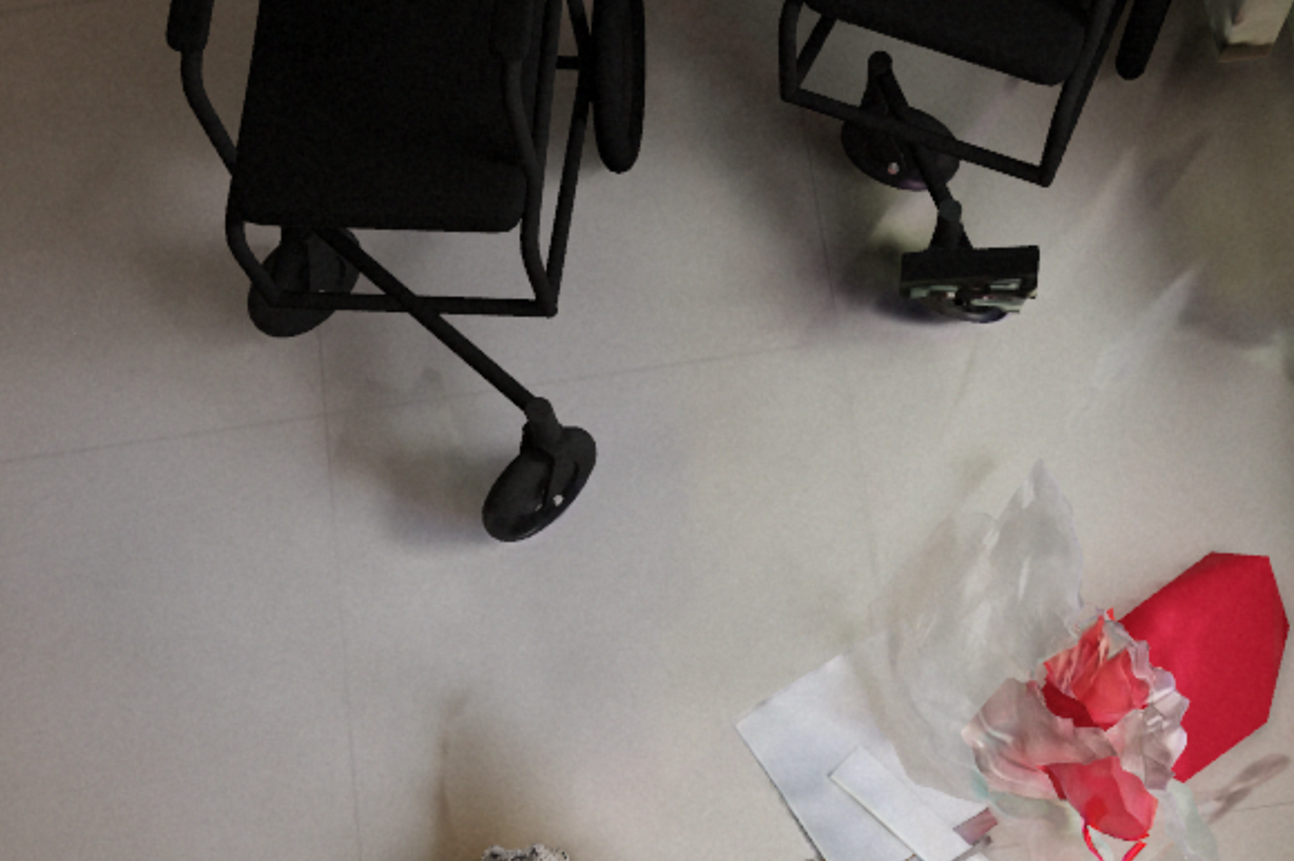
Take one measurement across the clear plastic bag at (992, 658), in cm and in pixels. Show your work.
Physical size ≈ 53.8 cm
Opposite edges: (868, 605), (1220, 756)
Size in pixels = sqrt((1220 - 868)^2 + (756 - 605)^2) = 383 px
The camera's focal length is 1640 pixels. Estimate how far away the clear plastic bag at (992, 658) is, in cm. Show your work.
Distance from the camera = focal length * physical size / size in pixels = 1640 * 53.8 / 383 = 230.4 cm
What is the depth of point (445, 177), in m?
2.037
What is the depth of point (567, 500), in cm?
243.8
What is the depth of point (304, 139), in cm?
205.7
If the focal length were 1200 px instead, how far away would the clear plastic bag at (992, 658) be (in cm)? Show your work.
Distance from the camera = focal length * physical size / size in pixels = 1200 * 53.8 / 383 = 168.6 cm
